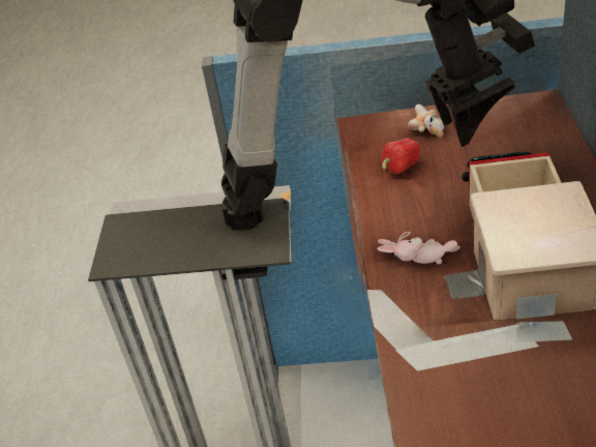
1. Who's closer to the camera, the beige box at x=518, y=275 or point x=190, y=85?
The beige box at x=518, y=275 is closer to the camera.
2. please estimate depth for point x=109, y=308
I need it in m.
Around 1.29 metres.
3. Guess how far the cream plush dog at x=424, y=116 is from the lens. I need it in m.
The cream plush dog at x=424, y=116 sits about 1.45 metres away.
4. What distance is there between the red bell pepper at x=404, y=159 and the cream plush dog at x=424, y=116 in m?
Around 0.14 metres, point to point.
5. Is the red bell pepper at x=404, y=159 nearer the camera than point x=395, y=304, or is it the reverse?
Should be point x=395, y=304.
